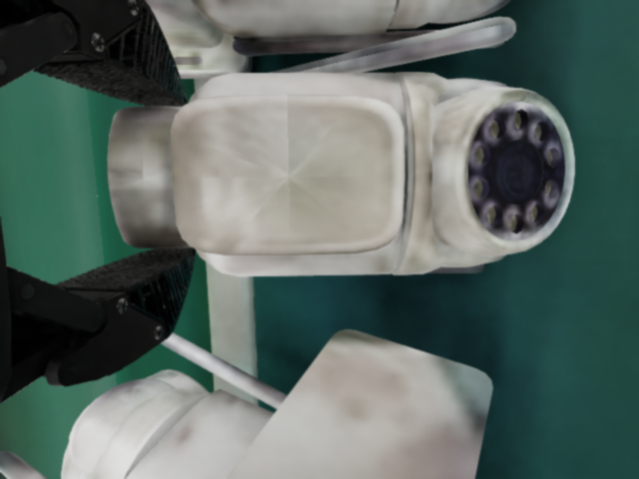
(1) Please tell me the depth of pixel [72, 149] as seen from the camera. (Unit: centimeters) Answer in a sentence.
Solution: In camera coordinates, pixel [72, 149] has a depth of 34.8cm.
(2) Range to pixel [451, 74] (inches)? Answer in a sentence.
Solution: From the lens, pixel [451, 74] is about 8.1in away.
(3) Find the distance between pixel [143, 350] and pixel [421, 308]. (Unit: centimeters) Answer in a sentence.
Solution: The vector from pixel [143, 350] to pixel [421, 308] has a length of 14.8cm.
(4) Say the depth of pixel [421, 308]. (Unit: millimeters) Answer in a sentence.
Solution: Looking through the camera, pixel [421, 308] is about 230mm away.
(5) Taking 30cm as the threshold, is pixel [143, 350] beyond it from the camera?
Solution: no
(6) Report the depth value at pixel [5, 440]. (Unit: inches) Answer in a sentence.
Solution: From where the picture was taken, pixel [5, 440] is about 18.9in away.
